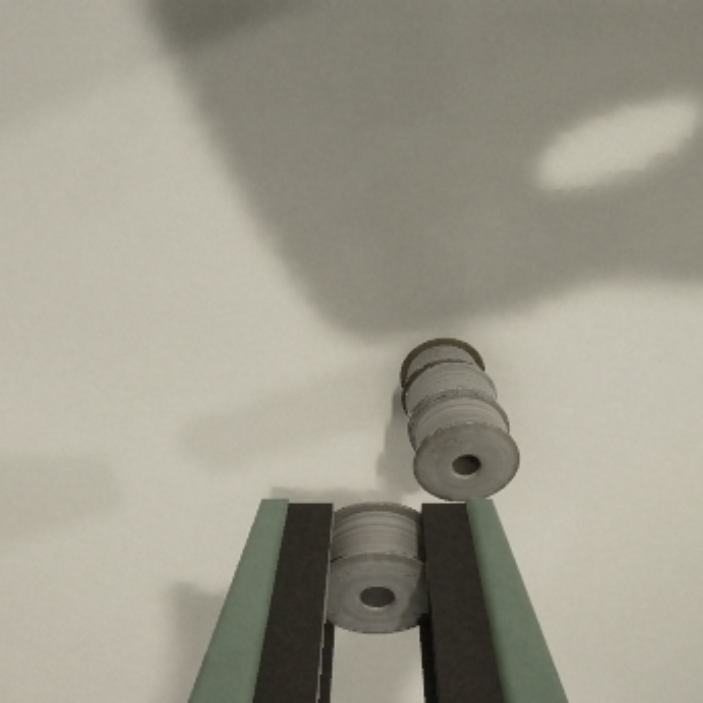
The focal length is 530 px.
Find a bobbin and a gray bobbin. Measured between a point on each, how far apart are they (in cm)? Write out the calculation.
Bobbin: at (443, 353), depth ~ 12.9 cm
Gray bobbin: at (461, 373), depth ~ 11.9 cm
Difference in the image plane ~ 0.6 cm
Depth difference = 12.9 - 11.9 = 1.0 cm
Total distance = sqrt(difference in the image plane**2 + depth difference**2) = sqrt(0.6**2 + 1.0**2) = 1.2 cm
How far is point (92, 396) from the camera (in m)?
0.144
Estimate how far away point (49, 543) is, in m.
0.178
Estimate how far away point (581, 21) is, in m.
0.096
